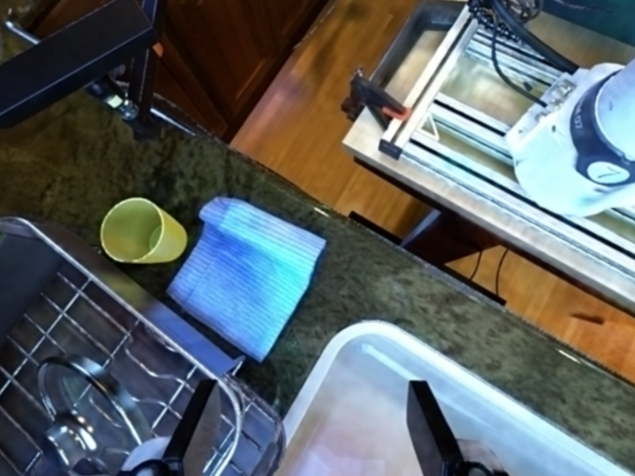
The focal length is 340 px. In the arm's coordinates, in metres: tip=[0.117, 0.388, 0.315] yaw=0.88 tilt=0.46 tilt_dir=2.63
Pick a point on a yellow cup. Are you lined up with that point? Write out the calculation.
Yellow cup: at (132, 229)
Going straight down, the gripper lands at: (333, 328)
Error right in the image ≈ -0.260 m
Error up in the image ≈ 0.124 m
Image right, in the arm's axes = (cos(yaw), sin(yaw)) = (cos(0.88), sin(0.88)) = (0.637, 0.771)
Image up, in the arm's axes = (-sin(yaw), cos(yaw)) = (-0.771, 0.637)
Move = error right × image right + error up × image up = -0.260 × (0.637, 0.771) + 0.124 × (-0.771, 0.637) = (-0.261, -0.121) m
New position = tip + move = (0.117, 0.388) + (-0.261, -0.121) = (-0.144, 0.267) m
Distance to move = √((-0.261)² + (-0.121)²) = 0.288 m
Lined up (within 0.02 m)? 0.288 ≥ 0.02, so no
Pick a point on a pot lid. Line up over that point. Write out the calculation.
Pot lid: at (97, 424)
Going straight down, the gripper lands at: (333, 328)
Error right in the image ≈ -0.212 m
Error up in the image ≈ -0.075 m
Image right, in the arm's axes = (cos(yaw), sin(yaw)) = (cos(0.88), sin(0.88)) = (0.637, 0.771)
Image up, in the arm's axes = (-sin(yaw), cos(yaw)) = (-0.771, 0.637)
Move = error right × image right + error up × image up = -0.212 × (0.637, 0.771) + (-0.075) × (-0.771, 0.637) = (-0.077, -0.211) m
New position = tip + move = (0.117, 0.388) + (-0.077, -0.211) = (0.040, 0.177) m
Distance to move = √((-0.077)² + (-0.211)²) = 0.225 m
Lined up already (within 0.02 m)? 0.225 ≥ 0.02, so no
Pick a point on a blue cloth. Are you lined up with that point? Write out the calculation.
Blue cloth: at (220, 280)
Going straight down, the gripper lands at: (333, 328)
Error right in the image ≈ -0.148 m
Error up in the image ≈ 0.059 m
Image right, in the arm's axes = (cos(yaw), sin(yaw)) = (cos(0.88), sin(0.88)) = (0.637, 0.771)
Image up, in the arm's axes = (-sin(yaw), cos(yaw)) = (-0.771, 0.637)
Move = error right × image right + error up × image up = -0.148 × (0.637, 0.771) + 0.059 × (-0.771, 0.637) = (-0.140, -0.077) m
New position = tip + move = (0.117, 0.388) + (-0.140, -0.077) = (-0.023, 0.311) m
Distance to move = √((-0.140)² + (-0.077)²) = 0.160 m
Lined up (within 0.02 m)? 0.160 ≥ 0.02, so no
